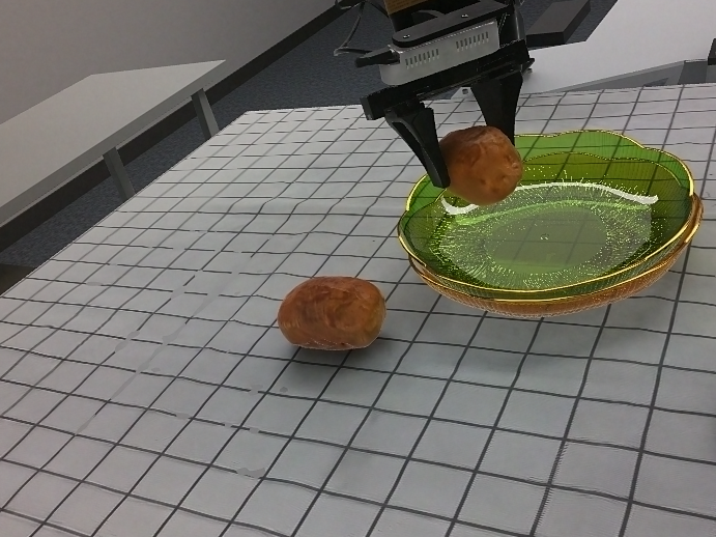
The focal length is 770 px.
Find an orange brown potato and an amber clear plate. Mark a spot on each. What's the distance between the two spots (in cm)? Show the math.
Orange brown potato: pixel (474, 162), depth ~ 60.1 cm
Amber clear plate: pixel (627, 289), depth ~ 56.4 cm
Offset across the image ~ 14.4 cm
Depth offset = 60.1 - 56.4 = 3.7 cm
Total distance = sqrt(offset across the image**2 + depth offset**2) = sqrt(14.4**2 + 3.7**2) = 14.9 cm
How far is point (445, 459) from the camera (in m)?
0.506
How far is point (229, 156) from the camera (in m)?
1.102
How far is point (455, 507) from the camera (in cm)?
47.2
